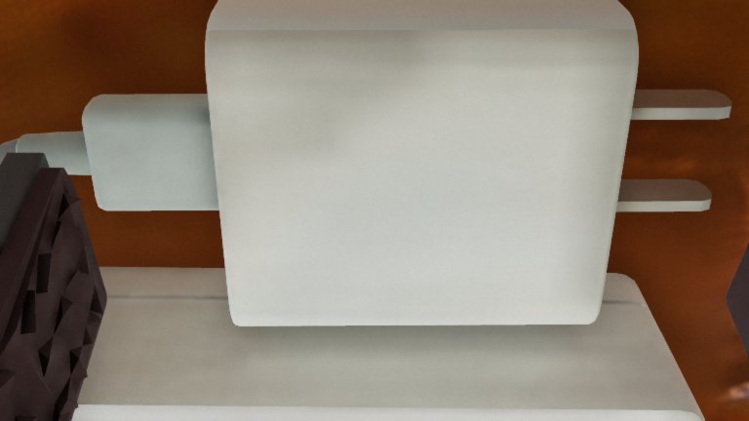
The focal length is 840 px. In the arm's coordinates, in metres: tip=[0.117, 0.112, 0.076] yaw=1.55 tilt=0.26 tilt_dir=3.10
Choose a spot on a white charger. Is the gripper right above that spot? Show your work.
White charger: at (310, 126)
Going straight down, the gripper lands at: (418, 188)
Offset right in the image ≈ -0.012 m
Offset up in the image ≈ 0.007 m
Image right, in the arm's axes = (cos(yaw), sin(yaw)) = (cos(1.55), sin(1.55)) = (0.021, 1.000)
Image up, in the arm's axes = (-sin(yaw), cos(yaw)) = (-1.000, 0.021)
Move = offset right × image right + offset up × image up = -0.012 × (0.021, 1.000) + 0.007 × (-1.000, 0.021) = (-0.007, -0.012) m
Target = tip + move = (0.117, 0.112) + (-0.007, -0.012) = (0.110, 0.100) m
Length of the move = √((-0.007)² + (-0.012)²) = 0.014 m
Lined up (within 0.02 m)? 0.014 < 0.02, so yes
